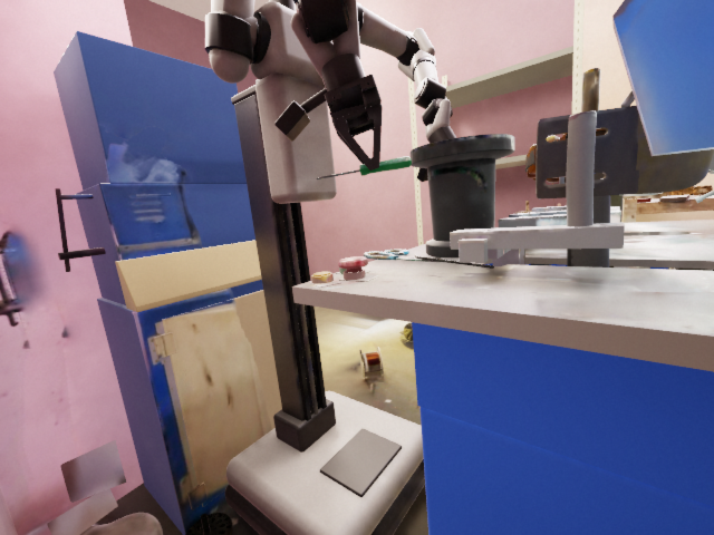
Input: How far apart, point to point, are the black round spool seen at <449, 168> and point <308, 65> in cm? Format: JSON
Output: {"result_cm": 46.6}
Input: I need to know if the black round spool seen at <449, 168> is closer than 90 centimetres to the camera. Format: JSON
Output: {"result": true}
Input: What's the z-distance of the blue handled scissors seen at <392, 255> from the camera in cm? Format: JSON
Output: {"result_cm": 54.5}
